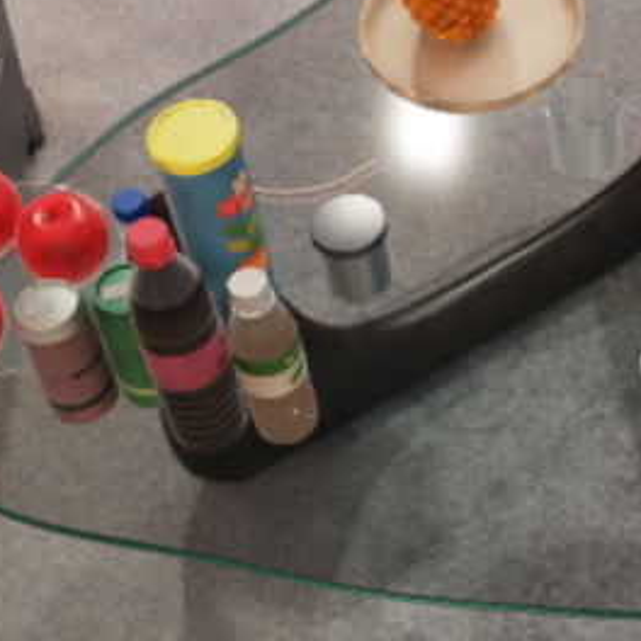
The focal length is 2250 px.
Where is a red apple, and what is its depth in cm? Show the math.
Pixel: (69, 248)
Endpoints: (15, 239), (108, 239)
Size in the image = 108 - 15 = 93 px
True size: about 7.4 cm
Distance = focal length * true size / size in the image = 2250 * 7.4 / 93 = 179.0 cm
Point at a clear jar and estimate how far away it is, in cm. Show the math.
Pixel: (350, 222)
Endpoints: (340, 194), (367, 303)
Size in the image = sqrt((367 - 340)^2 + (303 - 194)^2) = 112 px
True size: about 8.9 cm
Distance = focal length * true size / size in the image = 2250 * 8.9 / 112 = 178.8 cm
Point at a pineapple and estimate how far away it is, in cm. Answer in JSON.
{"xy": [447, 1], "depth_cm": 189.7}
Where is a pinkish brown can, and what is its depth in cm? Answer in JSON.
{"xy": [52, 333], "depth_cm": 166.8}
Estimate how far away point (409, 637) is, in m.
2.040
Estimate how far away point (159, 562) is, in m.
2.134
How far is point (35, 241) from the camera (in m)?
1.791
